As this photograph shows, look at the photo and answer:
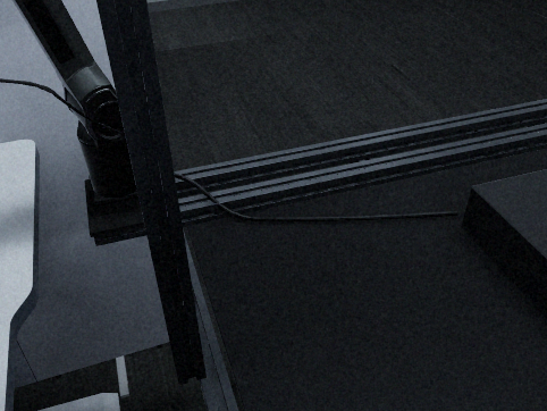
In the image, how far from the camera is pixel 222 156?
222.7 centimetres

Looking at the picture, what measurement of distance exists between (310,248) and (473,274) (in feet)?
0.683

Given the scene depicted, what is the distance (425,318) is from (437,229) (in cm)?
16.4

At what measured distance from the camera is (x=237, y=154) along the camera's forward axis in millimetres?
2232

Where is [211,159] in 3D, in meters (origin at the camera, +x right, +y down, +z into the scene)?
(-0.252, -0.187, 2.209)

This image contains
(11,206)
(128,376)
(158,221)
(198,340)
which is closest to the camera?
(158,221)

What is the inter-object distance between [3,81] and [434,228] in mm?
570

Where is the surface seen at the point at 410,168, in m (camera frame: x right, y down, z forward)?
(0.214, -0.057, 0.859)

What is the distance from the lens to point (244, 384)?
567 mm

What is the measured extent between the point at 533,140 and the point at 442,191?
0.673 feet

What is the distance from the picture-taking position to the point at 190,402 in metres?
1.343

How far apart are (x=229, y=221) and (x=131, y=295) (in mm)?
648

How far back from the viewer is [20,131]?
3.243ft

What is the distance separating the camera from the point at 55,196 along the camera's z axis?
1092 millimetres

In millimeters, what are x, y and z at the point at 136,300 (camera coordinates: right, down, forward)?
(-340, 236, 1338)

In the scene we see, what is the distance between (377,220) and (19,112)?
26.09 inches

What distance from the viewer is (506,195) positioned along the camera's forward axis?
0.701 meters

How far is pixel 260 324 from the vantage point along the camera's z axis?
63.0 centimetres

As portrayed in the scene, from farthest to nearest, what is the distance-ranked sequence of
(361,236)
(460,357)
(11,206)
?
(11,206) > (361,236) > (460,357)

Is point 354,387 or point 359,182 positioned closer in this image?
point 354,387

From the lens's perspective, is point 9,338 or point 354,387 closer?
point 354,387

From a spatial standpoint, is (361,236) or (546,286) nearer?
(546,286)

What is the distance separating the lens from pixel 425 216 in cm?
77.5
